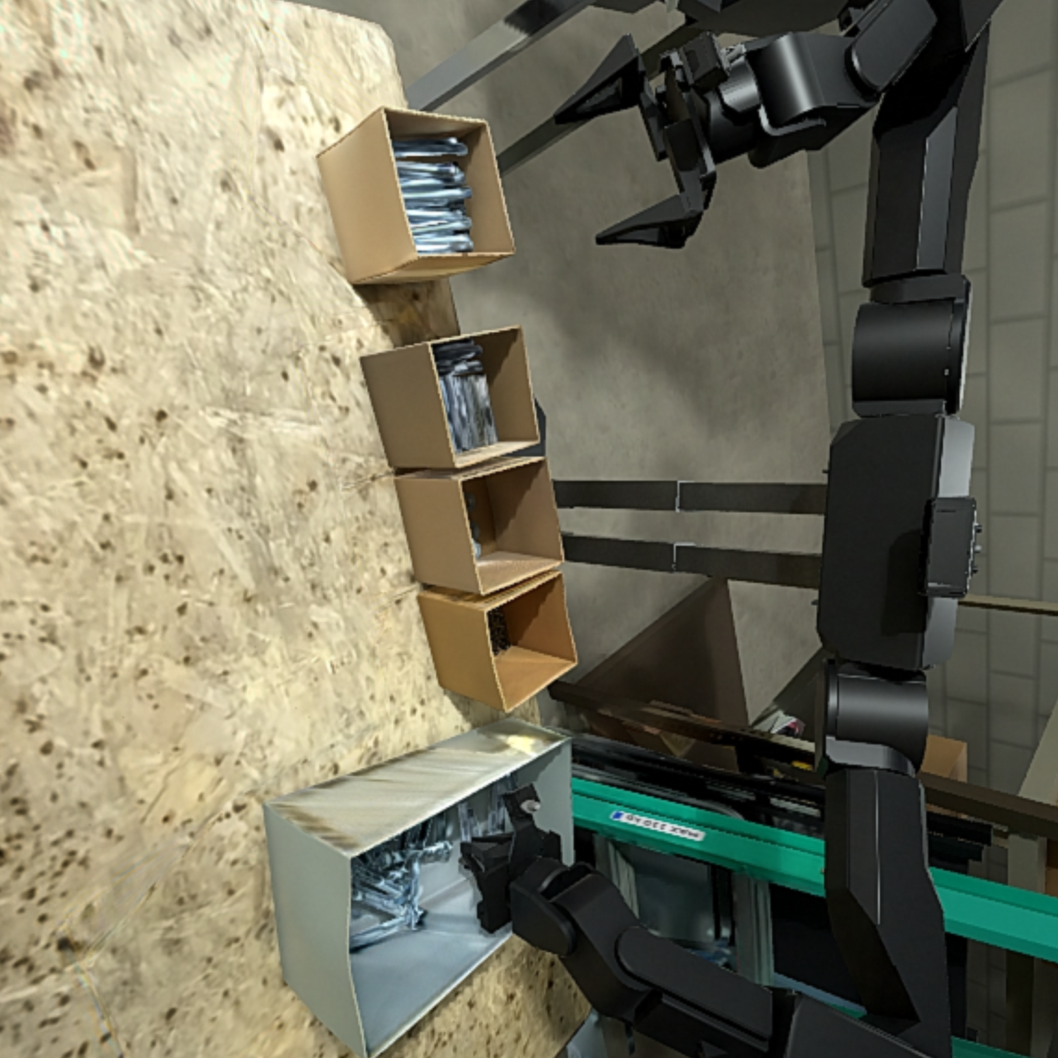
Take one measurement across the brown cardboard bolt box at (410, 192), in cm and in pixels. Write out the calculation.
True size ≈ 15.0 cm
Edges: (330, 210), (498, 173)
Size in the image = √((498 − 330)² + (210 − 173)²) = 172 px
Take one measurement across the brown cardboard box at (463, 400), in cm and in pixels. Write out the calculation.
True size ≈ 15.1 cm
Edges: (375, 418), (532, 387)
Size in the image = √((532 − 375)² + (418 − 387)²) = 160 px
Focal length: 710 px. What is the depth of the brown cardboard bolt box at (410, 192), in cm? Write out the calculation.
Depth = focal length × true size ÷ size in the image = 710 × 15.0 ÷ 172 = 61.9 cm
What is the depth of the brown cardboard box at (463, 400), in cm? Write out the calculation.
Depth = focal length × true size ÷ size in the image = 710 × 15.1 ÷ 160 = 67.0 cm
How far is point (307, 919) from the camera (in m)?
0.59
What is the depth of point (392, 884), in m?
0.71
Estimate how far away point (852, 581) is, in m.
0.77
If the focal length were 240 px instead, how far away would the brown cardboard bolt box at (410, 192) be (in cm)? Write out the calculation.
Depth = focal length × true size ÷ size in the image = 240 × 15.0 ÷ 172 = 20.9 cm
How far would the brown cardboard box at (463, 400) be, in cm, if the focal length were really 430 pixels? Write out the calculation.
Depth = focal length × true size ÷ size in the image = 430 × 15.1 ÷ 160 = 40.6 cm
